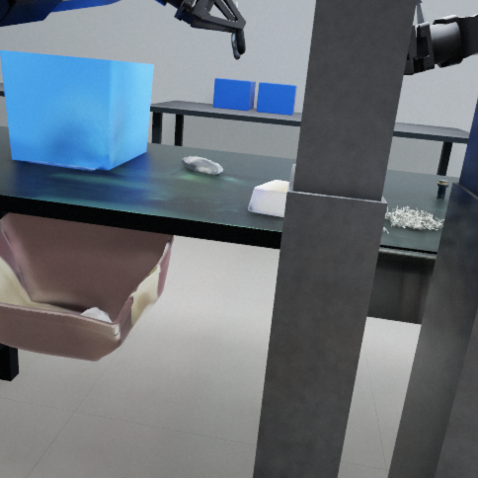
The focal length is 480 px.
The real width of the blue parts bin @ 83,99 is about 19.0 cm.
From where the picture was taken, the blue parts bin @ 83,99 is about 81.6 cm away.
